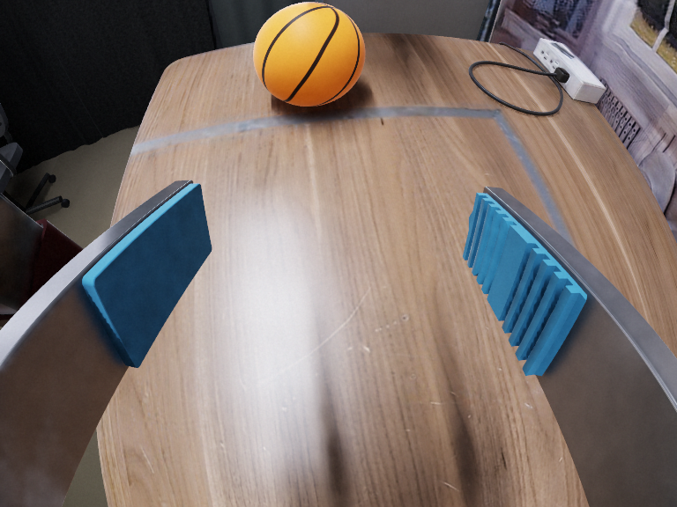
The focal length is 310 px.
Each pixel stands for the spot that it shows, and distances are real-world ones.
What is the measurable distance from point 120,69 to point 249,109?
159.4cm

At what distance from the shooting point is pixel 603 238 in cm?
26.6

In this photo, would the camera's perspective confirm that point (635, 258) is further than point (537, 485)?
Yes

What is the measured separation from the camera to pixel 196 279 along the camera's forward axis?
0.243 meters

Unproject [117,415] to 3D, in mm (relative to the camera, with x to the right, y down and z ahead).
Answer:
(-186, 136, 190)

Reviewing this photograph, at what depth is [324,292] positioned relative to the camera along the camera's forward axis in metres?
0.241

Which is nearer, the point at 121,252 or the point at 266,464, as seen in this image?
the point at 121,252

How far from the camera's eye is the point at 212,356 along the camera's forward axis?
0.714 feet

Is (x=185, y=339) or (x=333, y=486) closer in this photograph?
(x=333, y=486)

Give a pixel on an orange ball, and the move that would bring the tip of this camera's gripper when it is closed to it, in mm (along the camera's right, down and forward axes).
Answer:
[324,42], offset (-12, -181, 153)

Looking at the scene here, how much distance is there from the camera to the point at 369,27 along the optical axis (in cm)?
133.3

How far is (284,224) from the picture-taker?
0.266 metres

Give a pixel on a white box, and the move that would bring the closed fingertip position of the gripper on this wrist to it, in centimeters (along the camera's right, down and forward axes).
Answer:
(559, 67), offset (37.8, -31.0, 28.6)

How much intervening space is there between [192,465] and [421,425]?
0.579 feet

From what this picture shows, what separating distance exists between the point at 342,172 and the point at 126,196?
0.236 m

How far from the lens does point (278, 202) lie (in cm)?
27.5

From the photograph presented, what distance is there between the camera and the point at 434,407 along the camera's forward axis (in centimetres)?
20.3

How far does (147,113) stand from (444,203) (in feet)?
1.296

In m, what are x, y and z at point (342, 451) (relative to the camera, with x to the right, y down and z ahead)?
(0.003, 0.141, 0.190)
